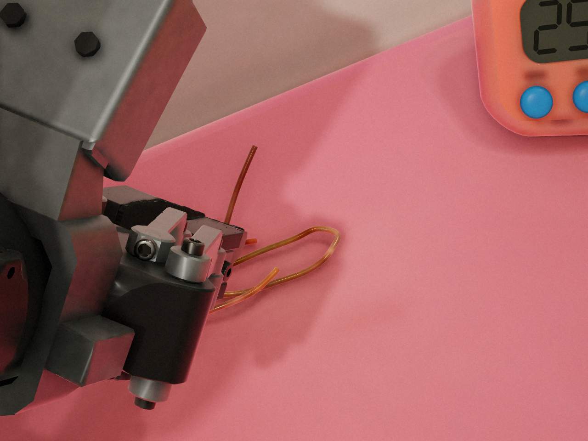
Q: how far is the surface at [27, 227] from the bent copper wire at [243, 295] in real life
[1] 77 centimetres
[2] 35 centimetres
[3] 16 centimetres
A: 3
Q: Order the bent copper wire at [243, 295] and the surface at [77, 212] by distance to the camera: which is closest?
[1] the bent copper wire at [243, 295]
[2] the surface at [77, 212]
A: 2
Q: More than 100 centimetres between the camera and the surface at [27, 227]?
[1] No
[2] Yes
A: 1
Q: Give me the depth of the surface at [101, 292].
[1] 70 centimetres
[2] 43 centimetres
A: 2
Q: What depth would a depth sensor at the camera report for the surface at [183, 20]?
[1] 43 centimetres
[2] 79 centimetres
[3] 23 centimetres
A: 1
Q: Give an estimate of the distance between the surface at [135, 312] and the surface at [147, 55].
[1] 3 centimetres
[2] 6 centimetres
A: 2
